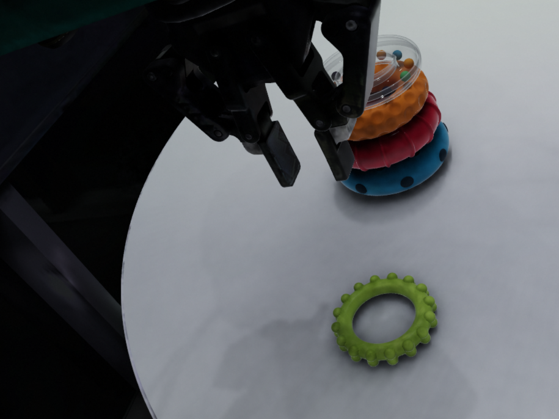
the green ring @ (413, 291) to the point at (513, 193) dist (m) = 0.11
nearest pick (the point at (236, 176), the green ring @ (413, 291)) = green ring @ (413, 291)
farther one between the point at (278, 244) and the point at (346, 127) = point at (278, 244)
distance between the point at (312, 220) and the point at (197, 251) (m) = 0.11
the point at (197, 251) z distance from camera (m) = 0.52
